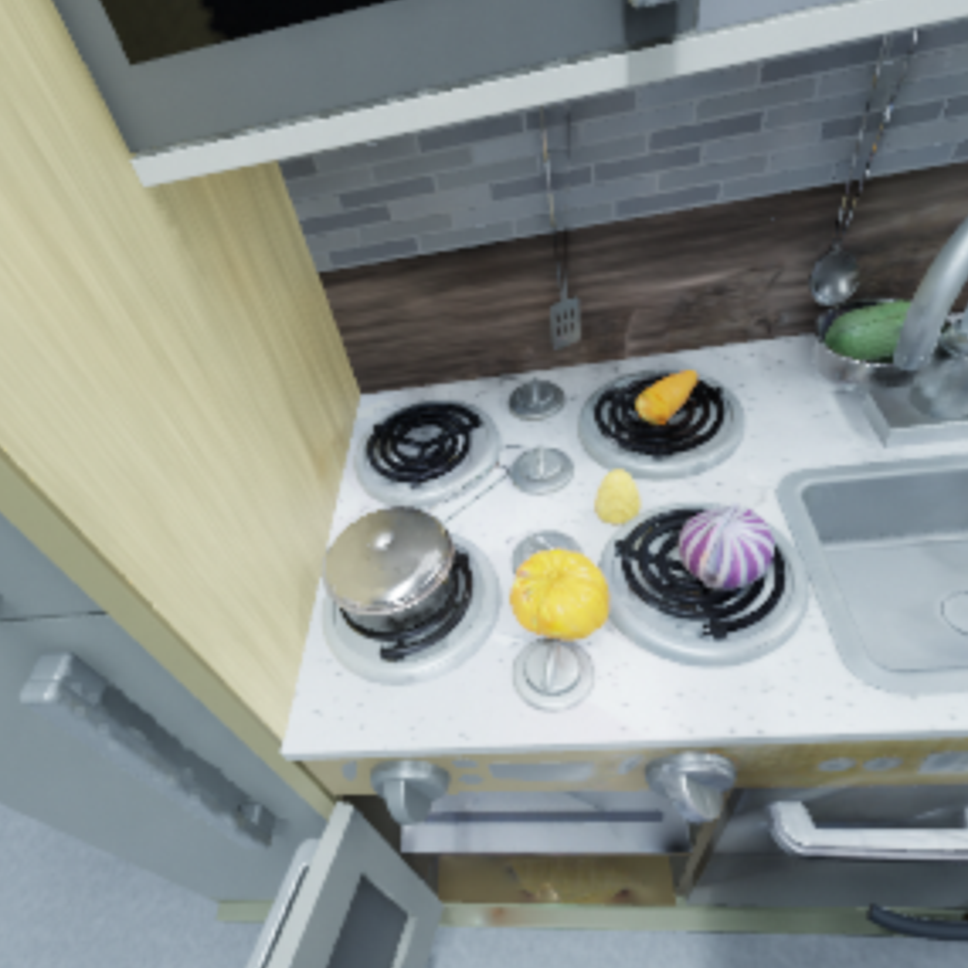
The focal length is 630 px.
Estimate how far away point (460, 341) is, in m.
0.598
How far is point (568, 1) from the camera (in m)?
0.253
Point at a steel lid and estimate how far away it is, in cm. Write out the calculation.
Position in the image: (371, 565)
Endpoints: (326, 557), (447, 557)
Size in pixels = 447 − 326 = 121 px
Real size ≈ 8.5 cm
Depth = focal length × real size / size in pixels = 630 × 8.5 / 121 = 44.3 cm
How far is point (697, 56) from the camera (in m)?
0.264
